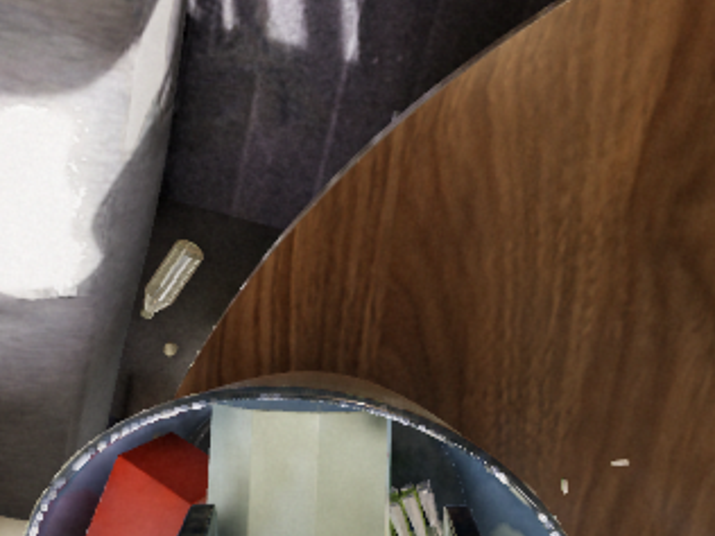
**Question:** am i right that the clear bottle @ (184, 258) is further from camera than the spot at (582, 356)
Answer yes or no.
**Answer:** yes

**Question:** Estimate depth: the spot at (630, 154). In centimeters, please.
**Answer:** About 19.7 cm from the camera.

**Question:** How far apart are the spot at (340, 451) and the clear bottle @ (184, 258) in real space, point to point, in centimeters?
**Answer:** Estimated: 118.5 cm.

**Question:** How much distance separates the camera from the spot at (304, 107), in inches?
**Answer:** That's 48.8 in.

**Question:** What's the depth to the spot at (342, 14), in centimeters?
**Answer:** The spot at (342, 14) sits about 118.3 cm away.

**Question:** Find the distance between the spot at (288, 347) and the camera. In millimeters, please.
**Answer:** The depth is 224 mm.

